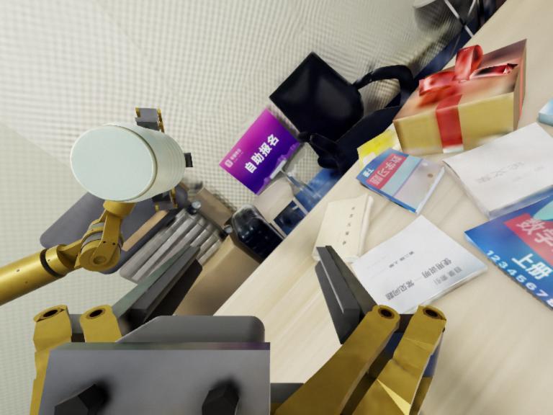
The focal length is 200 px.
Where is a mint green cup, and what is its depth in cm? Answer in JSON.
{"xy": [143, 169], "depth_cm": 17.5}
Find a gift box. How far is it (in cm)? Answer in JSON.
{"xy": [450, 101], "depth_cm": 45.7}
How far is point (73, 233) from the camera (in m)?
1.041
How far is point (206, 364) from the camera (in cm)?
2.5
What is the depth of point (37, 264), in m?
0.465
